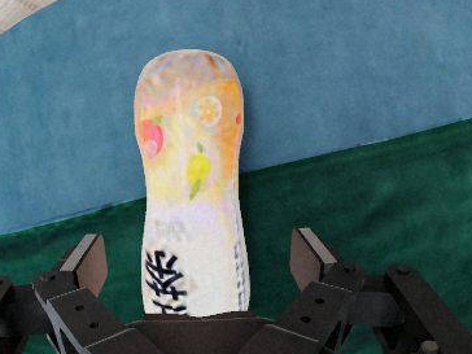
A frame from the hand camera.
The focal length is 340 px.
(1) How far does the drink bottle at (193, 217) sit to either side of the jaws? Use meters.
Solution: left by 0.002
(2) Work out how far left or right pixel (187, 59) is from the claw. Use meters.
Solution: left by 0.006
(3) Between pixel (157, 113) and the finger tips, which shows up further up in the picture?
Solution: pixel (157, 113)
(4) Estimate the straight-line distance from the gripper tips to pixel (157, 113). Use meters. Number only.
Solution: 0.071
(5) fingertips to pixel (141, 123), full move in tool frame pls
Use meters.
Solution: left by 0.030; up by 0.053; forward by 0.041
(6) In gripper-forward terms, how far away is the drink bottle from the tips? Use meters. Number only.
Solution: 0.019
